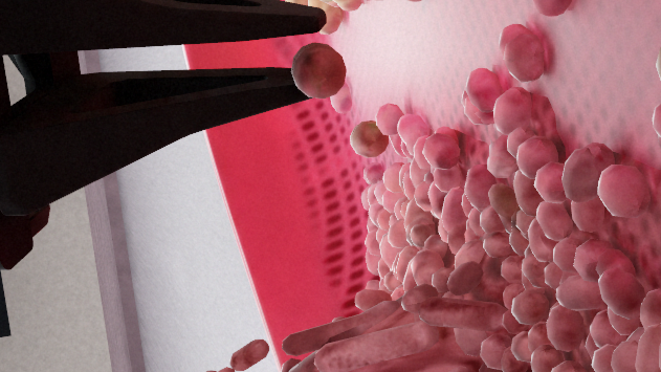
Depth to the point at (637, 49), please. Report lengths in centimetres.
26.4 centimetres
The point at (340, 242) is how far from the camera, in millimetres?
511 millimetres
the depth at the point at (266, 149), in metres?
0.540 metres
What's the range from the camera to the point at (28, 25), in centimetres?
26.1 centimetres
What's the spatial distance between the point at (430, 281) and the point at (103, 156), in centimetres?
13.3 centimetres
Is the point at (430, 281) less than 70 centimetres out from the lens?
yes
